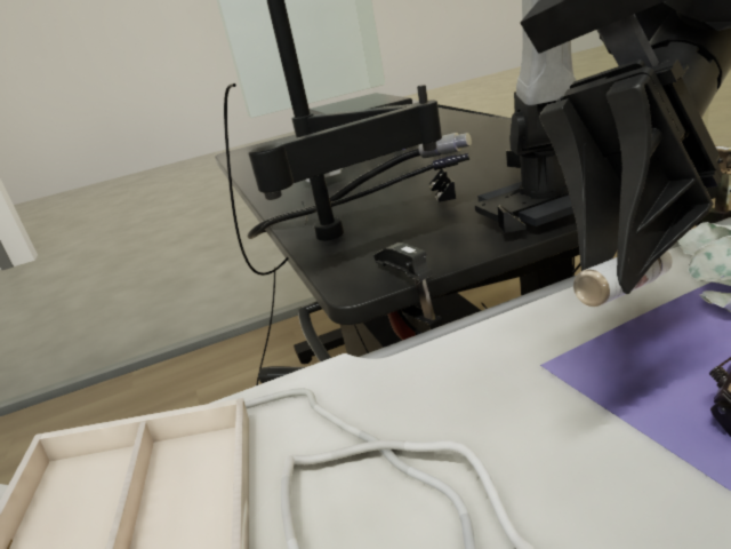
Could you work out the distance between the small bottle at 587,284 and the white cable at 432,479? Use millimetres.
The distance is about 184 millimetres.

Compute the depth difference, the point at 38,477 minus the small bottle at 587,284. Use millimetres.
It's 128 millimetres deeper.

Any idea how far the point at 569,376 is from the point at 268,394? Use millimetres.
~289 millimetres

